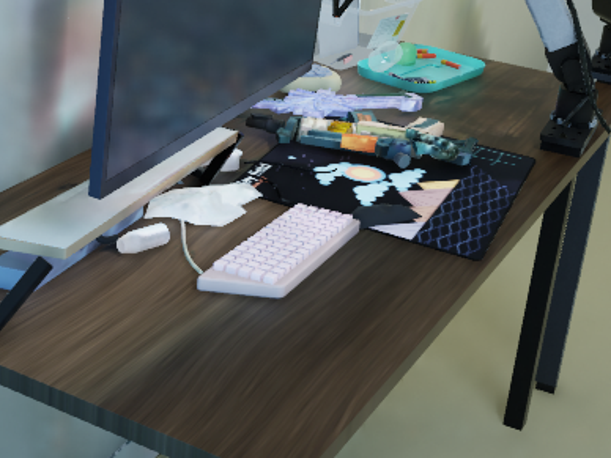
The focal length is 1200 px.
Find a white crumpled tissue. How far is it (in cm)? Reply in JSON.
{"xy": [186, 200], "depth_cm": 163.8}
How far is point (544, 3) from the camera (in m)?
1.941
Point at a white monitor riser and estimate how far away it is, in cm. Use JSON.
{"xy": [87, 216], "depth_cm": 142.3}
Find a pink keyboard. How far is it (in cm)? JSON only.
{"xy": [268, 265], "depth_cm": 146.3}
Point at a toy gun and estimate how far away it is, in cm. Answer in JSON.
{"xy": [366, 128], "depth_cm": 188.9}
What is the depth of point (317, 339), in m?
1.354
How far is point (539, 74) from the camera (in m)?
2.356
